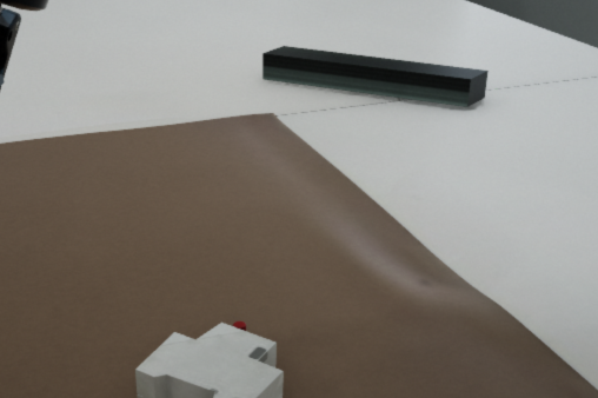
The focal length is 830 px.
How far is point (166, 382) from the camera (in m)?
0.474
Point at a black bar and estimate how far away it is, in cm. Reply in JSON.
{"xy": [454, 90], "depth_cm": 101.5}
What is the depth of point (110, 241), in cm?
68.3
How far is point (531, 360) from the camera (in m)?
0.554
